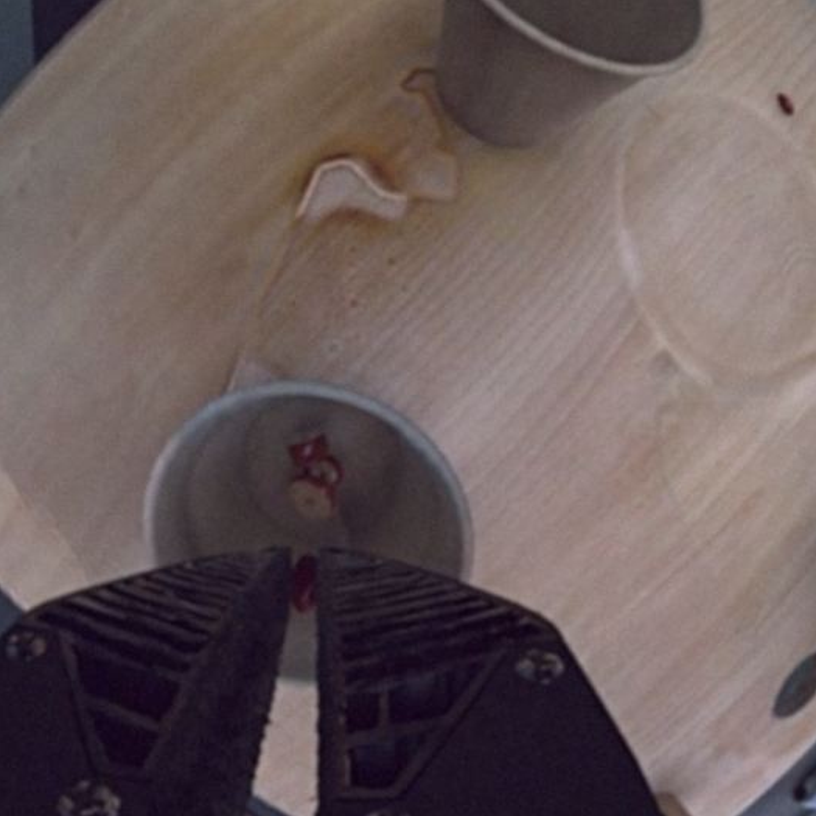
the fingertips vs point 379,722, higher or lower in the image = higher
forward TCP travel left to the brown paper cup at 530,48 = 0.015 metres
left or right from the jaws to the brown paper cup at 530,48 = right
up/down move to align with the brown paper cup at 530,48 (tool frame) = 0.115 metres up
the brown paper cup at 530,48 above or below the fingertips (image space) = above
